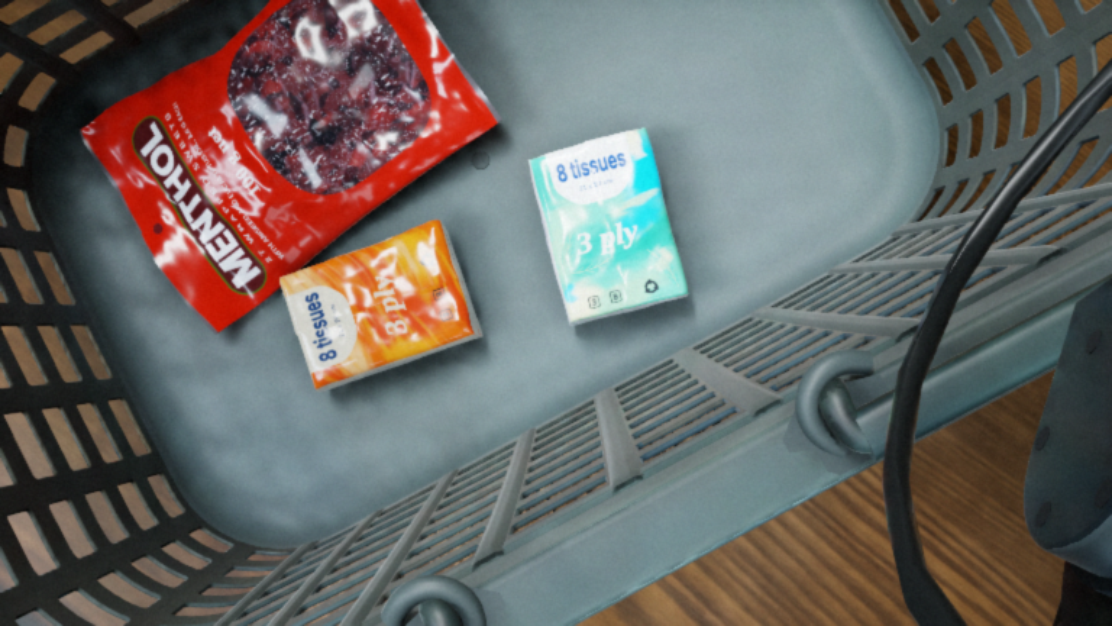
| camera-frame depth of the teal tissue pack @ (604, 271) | 45.8 cm. |
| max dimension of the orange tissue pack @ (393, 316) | 7.4 cm. |
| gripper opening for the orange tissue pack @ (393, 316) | 5.1 cm. |
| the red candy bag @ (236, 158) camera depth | 47.1 cm. |
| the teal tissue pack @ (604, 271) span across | 5.1 cm. |
